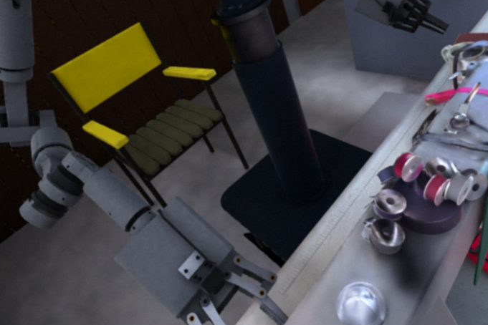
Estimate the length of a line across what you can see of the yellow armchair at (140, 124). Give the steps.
Physical size ~ 58.9 cm
Endpoints: (103, 146), (210, 85)
Apparent size = sqrt((210 - 103)**2 + (146 - 85)**2) = 123 px
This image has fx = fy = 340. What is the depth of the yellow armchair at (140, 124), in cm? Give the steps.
Depth = focal length * physical size / apparent size = 340 * 58.9 / 123 = 162.8 cm
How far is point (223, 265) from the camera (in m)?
0.390
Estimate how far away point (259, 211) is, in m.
1.249
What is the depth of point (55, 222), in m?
0.429
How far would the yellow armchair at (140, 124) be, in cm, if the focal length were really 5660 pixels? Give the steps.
Depth = focal length * physical size / apparent size = 5660 * 58.9 / 123 = 2710.4 cm
